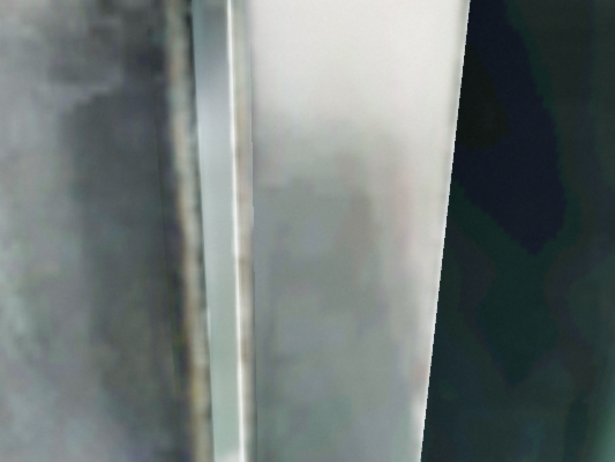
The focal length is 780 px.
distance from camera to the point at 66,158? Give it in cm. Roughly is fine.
11 cm.
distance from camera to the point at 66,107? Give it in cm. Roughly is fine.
11 cm.
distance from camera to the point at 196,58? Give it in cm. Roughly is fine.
10 cm.
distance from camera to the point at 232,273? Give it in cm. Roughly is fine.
8 cm.
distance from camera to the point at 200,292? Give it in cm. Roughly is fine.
12 cm.
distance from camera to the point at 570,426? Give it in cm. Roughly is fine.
18 cm.
